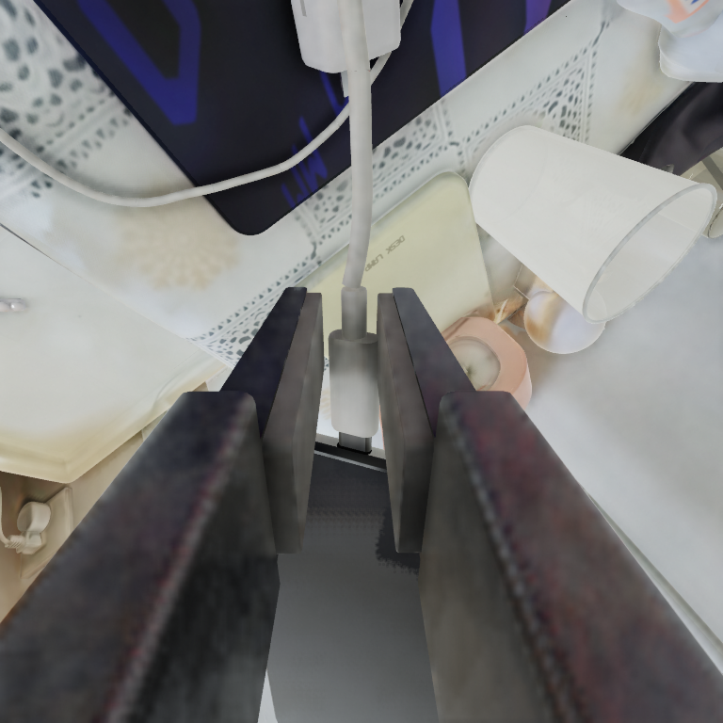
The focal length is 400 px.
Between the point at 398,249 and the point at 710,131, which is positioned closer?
the point at 398,249

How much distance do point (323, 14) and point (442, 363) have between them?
0.159m

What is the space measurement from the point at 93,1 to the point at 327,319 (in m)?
0.189

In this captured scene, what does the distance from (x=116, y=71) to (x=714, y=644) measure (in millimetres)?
407

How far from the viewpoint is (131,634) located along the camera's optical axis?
0.019 metres

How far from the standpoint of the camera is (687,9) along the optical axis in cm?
22.7

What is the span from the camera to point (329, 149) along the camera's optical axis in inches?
8.37

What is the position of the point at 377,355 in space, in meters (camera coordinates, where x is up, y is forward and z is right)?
(0.001, 0.083, 0.003)

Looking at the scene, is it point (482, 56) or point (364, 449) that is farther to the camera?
point (482, 56)

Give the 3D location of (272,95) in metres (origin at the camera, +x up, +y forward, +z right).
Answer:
(0.121, 0.183, -0.041)

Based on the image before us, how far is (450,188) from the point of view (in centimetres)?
26.1

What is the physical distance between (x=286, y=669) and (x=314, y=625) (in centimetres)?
3.8

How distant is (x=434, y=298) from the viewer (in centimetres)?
33.2

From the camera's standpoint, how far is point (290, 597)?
126mm

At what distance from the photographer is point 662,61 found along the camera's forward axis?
28.1 centimetres

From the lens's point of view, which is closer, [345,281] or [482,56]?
[345,281]

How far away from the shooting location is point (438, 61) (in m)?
0.209

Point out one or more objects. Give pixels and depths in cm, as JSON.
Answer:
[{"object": "translucent plastic cup", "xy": [541, 202], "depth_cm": 23.1}, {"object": "white charging cable", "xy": [360, 200], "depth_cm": 7.1}]
